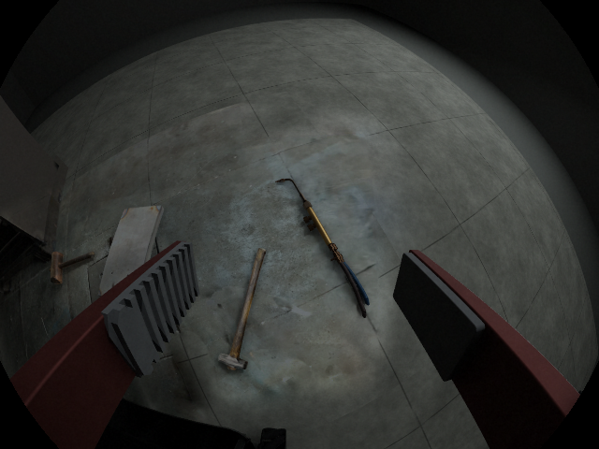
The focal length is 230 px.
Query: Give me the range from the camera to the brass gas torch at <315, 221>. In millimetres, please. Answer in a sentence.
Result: Looking through the camera, the brass gas torch at <315, 221> is about 761 mm away.
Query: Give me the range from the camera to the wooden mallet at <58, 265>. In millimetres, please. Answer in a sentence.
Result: Looking through the camera, the wooden mallet at <58, 265> is about 604 mm away.
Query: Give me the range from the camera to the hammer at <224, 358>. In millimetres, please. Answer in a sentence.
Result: Looking through the camera, the hammer at <224, 358> is about 560 mm away.
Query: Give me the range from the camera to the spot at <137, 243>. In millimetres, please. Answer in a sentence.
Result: Looking through the camera, the spot at <137, 243> is about 675 mm away.
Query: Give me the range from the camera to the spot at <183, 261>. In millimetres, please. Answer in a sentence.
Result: Looking through the camera, the spot at <183, 261> is about 63 mm away.
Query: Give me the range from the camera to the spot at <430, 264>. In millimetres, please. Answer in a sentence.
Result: Looking through the camera, the spot at <430, 264> is about 60 mm away.
